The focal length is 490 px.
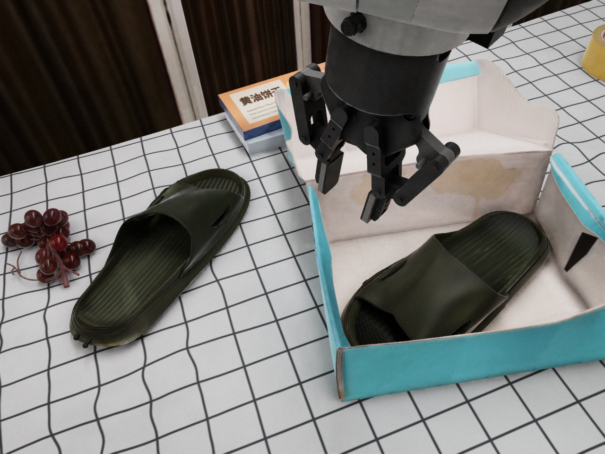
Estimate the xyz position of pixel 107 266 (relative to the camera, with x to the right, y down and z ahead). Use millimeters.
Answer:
(-225, 46, 567)

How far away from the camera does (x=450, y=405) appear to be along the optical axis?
18.34 inches

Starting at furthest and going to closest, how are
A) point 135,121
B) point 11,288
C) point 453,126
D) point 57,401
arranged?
1. point 135,121
2. point 453,126
3. point 11,288
4. point 57,401

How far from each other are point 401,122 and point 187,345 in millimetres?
335

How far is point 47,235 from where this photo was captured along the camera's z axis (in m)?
0.614

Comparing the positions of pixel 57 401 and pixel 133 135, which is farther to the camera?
pixel 133 135

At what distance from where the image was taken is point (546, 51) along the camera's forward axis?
862mm

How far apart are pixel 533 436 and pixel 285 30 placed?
3.387ft

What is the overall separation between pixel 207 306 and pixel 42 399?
18.5cm

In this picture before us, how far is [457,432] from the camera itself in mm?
449

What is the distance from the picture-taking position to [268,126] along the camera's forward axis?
708mm

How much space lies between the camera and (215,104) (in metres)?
0.940

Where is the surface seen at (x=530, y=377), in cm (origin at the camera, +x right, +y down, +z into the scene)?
(22.2, 14.7, 48.0)

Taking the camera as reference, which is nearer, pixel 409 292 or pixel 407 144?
pixel 407 144

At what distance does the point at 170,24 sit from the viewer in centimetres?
76.6

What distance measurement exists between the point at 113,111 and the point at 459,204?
1.956 ft

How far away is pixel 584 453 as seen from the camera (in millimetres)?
432
